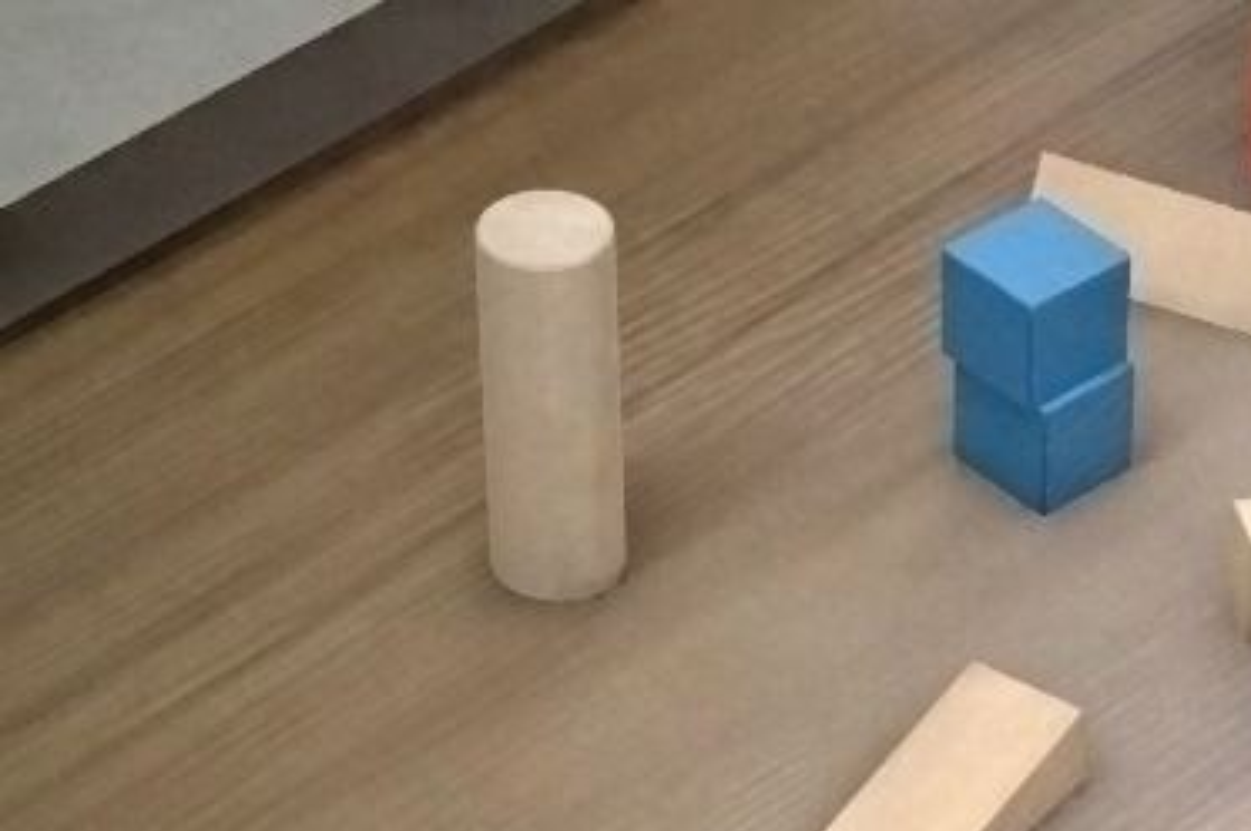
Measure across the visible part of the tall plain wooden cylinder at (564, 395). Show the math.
Actual span ≈ 2.9 cm
Endpoints: (483, 400), (620, 393)
Span in the image = √((620 - 483)² + (400 - 393)²) = 137 px
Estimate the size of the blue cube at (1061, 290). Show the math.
Actual span ≈ 4.9 cm
Endpoints: (942, 350), (1129, 257)
Span in the image = √((1129 - 942)² + (350 - 257)²) = 209 px
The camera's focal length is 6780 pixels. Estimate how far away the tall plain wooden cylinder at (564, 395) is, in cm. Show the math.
Depth = focal length × actual span / span in the image = 6780 × 2.9 / 137 = 143.5 cm
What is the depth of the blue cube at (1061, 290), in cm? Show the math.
Depth = focal length × actual span / span in the image = 6780 × 4.9 / 209 = 159.0 cm
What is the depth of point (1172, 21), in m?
1.657
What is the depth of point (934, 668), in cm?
146.3
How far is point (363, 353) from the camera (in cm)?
154.2
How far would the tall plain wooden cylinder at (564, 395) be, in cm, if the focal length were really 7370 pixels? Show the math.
Depth = focal length × actual span / span in the image = 7370 × 2.9 / 137 = 156.0 cm
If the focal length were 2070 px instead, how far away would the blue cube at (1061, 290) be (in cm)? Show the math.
Depth = focal length × actual span / span in the image = 2070 × 4.9 / 209 = 48.5 cm
